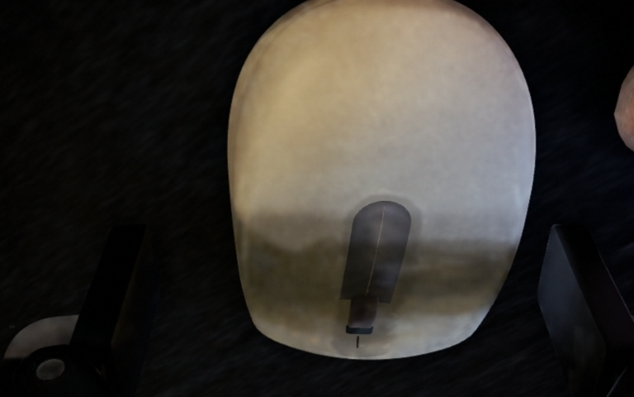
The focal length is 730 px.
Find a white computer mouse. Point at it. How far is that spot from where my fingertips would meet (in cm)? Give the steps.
Where the fingertips would meet: pixel (346, 223), depth ≈ 17.3 cm
White computer mouse: pixel (432, 199), depth ≈ 13.4 cm
Ahead = object depth - fingertip depth = 13.4 - 17.3 = -3.9 cm
Right of the fingertips ≈ 1.4 cm
Down from the fingertips ≈ -0.6 cm
Total distance = √(ahead² + right² + down²) = √((-3.9)² + 1.4² + (-0.6)²) = 4.2 cm
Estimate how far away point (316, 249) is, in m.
0.141
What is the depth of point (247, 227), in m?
0.143
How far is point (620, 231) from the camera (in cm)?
17.8
